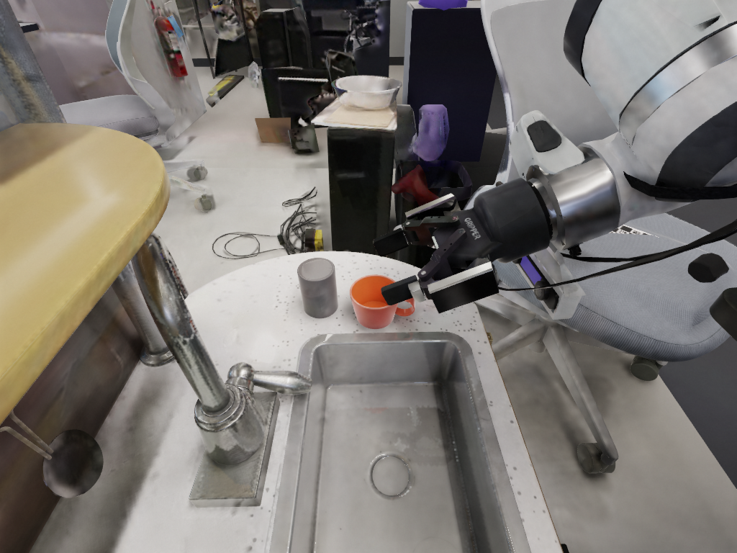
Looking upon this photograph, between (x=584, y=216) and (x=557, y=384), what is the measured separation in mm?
845

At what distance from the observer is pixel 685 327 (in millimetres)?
586

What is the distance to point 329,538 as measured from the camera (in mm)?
322

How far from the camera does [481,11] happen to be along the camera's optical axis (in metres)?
0.572

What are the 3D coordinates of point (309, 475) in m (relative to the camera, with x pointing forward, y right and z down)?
(0.328, -0.054, 0.181)

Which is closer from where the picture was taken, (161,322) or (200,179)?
(161,322)

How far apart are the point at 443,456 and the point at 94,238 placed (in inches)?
14.31

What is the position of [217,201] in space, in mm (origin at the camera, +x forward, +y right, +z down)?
(1823, -764, -378)

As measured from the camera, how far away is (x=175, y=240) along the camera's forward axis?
1564 millimetres

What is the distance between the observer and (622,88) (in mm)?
255

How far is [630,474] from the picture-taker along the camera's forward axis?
2.680 ft

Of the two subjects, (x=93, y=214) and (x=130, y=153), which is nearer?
(x=93, y=214)

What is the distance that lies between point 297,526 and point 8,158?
302 millimetres

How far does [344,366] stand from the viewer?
423 millimetres

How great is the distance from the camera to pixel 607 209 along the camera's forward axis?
307mm

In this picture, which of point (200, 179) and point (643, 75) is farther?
point (200, 179)

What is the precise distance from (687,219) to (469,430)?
75.95 inches
